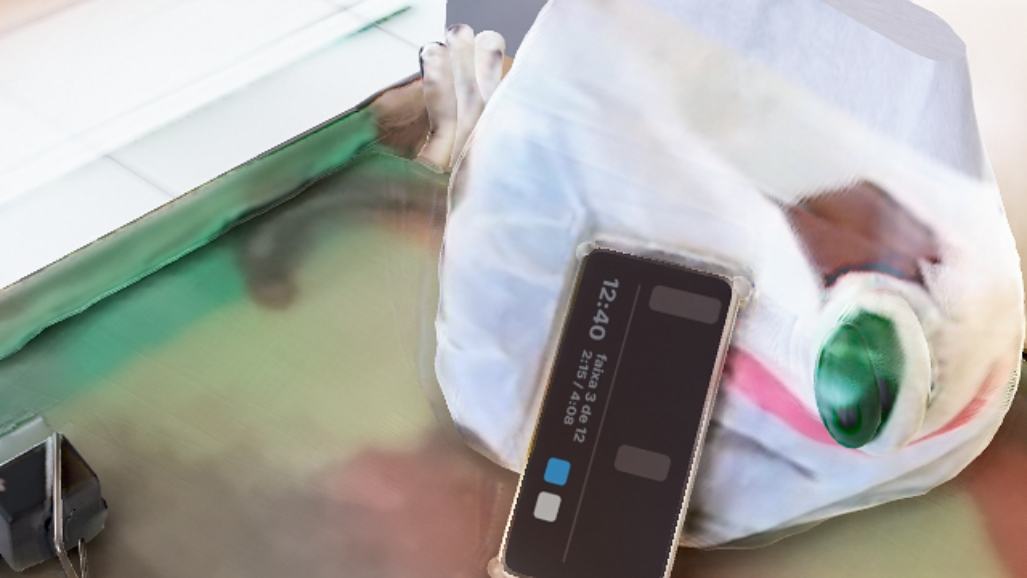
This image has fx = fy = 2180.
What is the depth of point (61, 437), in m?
0.997
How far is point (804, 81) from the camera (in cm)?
96.3
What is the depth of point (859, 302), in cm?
90.7
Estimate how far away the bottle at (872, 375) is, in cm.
90.6
